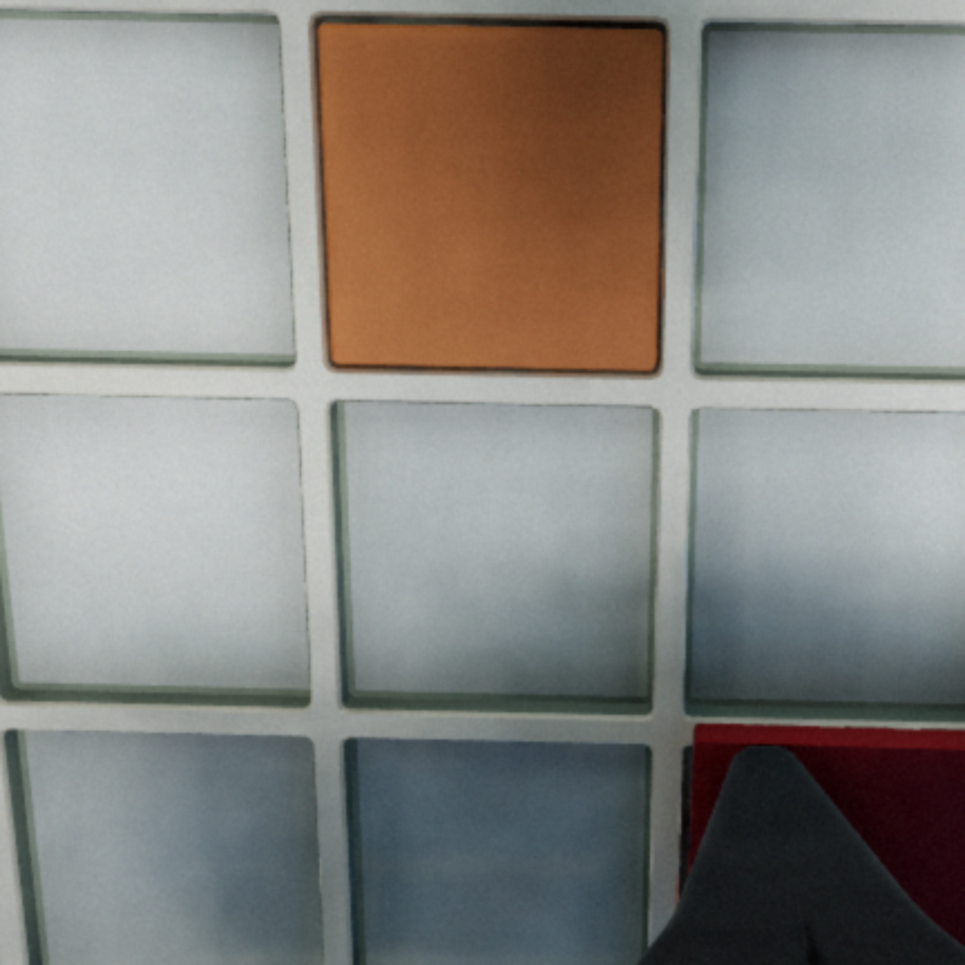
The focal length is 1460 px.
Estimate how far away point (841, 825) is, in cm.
10.1
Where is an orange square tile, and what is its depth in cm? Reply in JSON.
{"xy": [481, 139], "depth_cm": 11.1}
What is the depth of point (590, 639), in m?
0.12
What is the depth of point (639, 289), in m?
0.11
